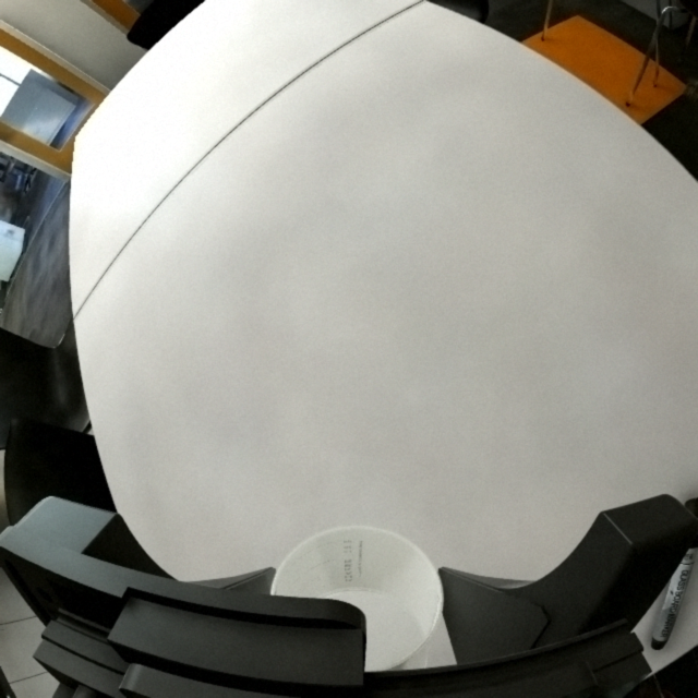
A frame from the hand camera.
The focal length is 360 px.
Find the distance between the marker near (684, 568) and the point at (481, 411). I need it in cm. 21.3cm
Camera distance of the marker near (684, 568)? I need it in cm. 14.6cm
how far away is the point at (197, 393) from the camera in this shot
I need it in cm. 35.6cm
The point at (681, 307) — depth? I need it in cm. 19.3cm
The point at (420, 261) — depth? I need it in cm. 28.3cm
